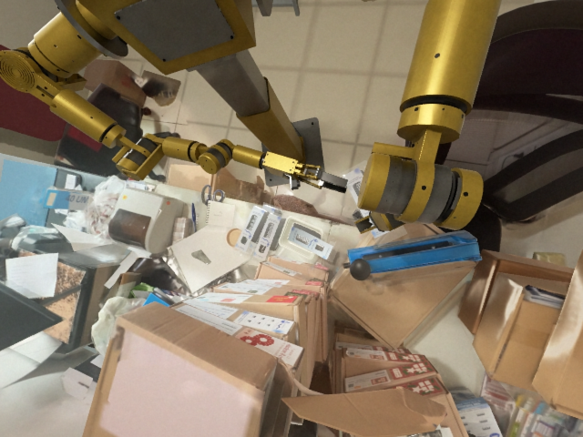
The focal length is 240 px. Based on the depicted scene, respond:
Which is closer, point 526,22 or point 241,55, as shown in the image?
point 526,22

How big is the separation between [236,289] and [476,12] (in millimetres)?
555

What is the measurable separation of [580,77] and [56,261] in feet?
5.22

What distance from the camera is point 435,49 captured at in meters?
0.22

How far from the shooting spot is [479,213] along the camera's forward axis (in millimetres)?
1021

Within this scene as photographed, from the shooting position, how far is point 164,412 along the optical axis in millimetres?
275

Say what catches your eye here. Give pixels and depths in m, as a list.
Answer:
- open cardboard box (524, 311): 0.560 m
- white label printer (130, 218): 0.904 m
- paper sheet (42, 281): 0.915 m

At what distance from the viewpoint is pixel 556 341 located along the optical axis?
1.740 ft

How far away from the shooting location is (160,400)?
0.28 meters

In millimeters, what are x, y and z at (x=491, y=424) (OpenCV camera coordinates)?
(571, 589, 678)

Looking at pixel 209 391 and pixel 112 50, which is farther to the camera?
pixel 112 50

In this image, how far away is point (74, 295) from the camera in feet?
2.91

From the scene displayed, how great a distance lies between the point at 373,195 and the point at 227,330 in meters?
0.29

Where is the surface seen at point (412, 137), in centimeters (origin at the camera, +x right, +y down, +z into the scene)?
(13.5, -9.1, 26.6)

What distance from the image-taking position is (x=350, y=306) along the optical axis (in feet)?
2.41

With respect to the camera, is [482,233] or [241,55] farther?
[482,233]

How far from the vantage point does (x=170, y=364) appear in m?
0.28

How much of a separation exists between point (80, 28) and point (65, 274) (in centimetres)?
82.9
